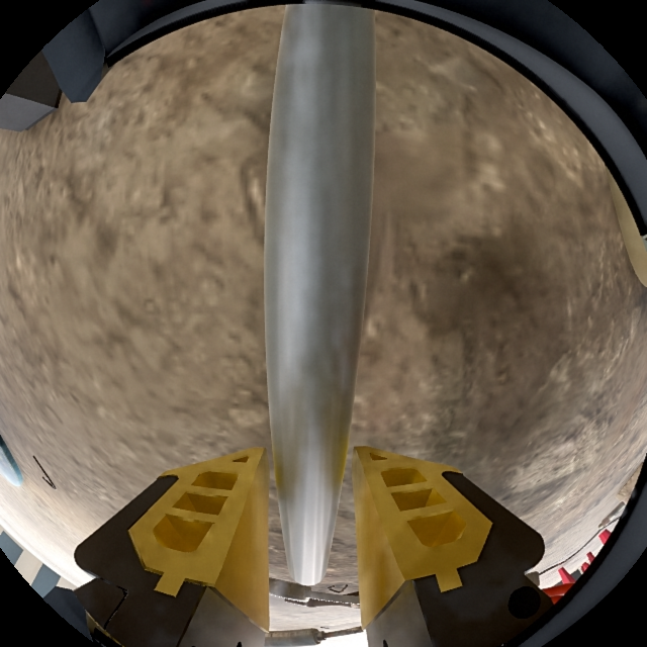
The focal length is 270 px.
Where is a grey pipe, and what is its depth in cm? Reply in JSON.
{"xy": [312, 126], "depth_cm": 4.2}
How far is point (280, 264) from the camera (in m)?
0.052
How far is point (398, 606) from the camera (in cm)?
2.7
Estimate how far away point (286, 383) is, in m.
0.060
